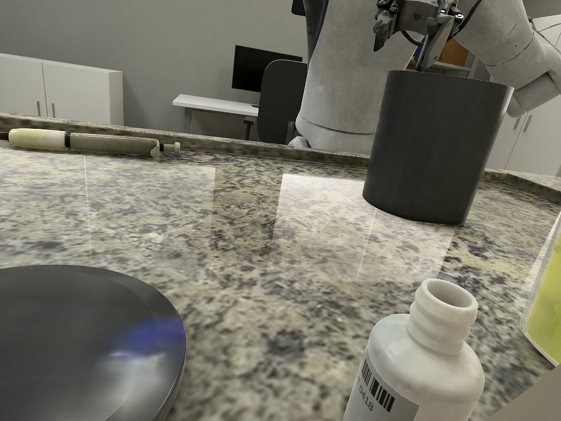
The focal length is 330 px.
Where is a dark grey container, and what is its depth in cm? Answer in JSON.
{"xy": [448, 155], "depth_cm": 35.8}
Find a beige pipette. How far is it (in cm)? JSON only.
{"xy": [23, 136], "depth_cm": 40.9}
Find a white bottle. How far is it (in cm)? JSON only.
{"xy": [409, 387], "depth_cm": 10.2}
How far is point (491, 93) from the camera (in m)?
0.33
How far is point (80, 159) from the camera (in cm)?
41.2
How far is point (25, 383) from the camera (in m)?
0.12
